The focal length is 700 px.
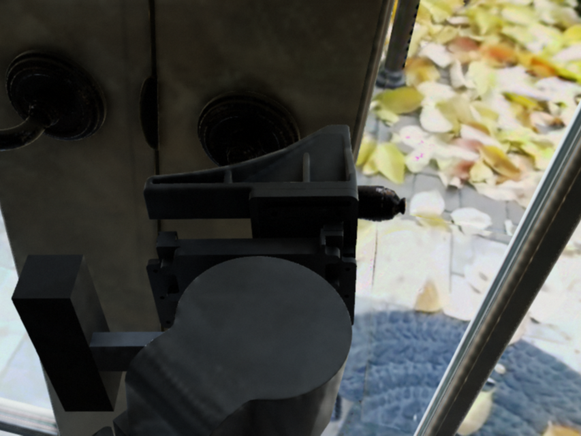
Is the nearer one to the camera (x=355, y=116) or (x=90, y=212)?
(x=355, y=116)

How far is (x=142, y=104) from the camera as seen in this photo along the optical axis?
0.459m

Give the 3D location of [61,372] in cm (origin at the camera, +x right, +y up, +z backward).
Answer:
(-10.9, -7.4, -33.3)

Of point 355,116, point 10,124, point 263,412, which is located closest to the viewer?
point 263,412

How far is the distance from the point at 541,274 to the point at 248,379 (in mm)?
348

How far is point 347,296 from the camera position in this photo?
35.0 centimetres

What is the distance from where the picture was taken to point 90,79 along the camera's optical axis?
1.481 ft

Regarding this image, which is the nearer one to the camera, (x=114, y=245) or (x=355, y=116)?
(x=355, y=116)

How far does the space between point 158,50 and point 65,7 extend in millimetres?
60

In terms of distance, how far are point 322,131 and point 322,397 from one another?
0.200 m

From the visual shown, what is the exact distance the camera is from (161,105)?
1.514 feet

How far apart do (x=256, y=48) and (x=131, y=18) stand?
77mm

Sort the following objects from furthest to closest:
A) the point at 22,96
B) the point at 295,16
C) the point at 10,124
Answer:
the point at 10,124
the point at 22,96
the point at 295,16

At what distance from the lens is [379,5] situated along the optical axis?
383 mm

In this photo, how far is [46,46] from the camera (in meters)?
0.446

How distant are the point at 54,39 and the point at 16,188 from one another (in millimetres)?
153

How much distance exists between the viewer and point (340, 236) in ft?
1.047

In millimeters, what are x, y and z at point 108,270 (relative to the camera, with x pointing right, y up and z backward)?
(-155, -44, -596)

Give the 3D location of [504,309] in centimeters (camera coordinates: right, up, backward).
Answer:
(16.3, -7.0, -53.2)

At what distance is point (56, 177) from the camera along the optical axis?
20.80 inches

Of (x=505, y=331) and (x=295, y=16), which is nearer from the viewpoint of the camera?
(x=295, y=16)

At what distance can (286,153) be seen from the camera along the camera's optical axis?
36.9cm

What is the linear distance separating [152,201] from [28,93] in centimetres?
18.6
